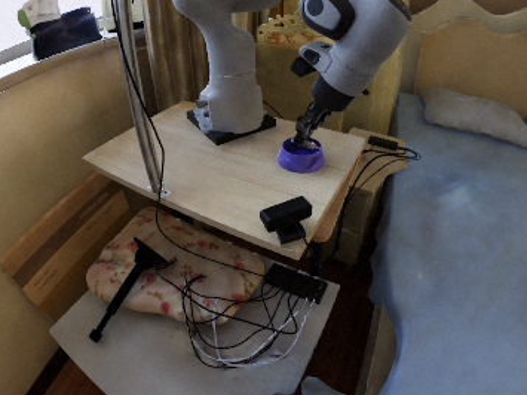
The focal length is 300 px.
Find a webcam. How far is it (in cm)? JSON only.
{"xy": [284, 229], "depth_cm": 46.2}
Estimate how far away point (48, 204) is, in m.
0.72
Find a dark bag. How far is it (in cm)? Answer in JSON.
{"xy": [46, 18], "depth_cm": 60.2}
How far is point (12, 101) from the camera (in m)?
0.54
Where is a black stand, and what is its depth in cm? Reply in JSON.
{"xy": [146, 260], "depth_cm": 63.4}
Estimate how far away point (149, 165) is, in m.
0.51
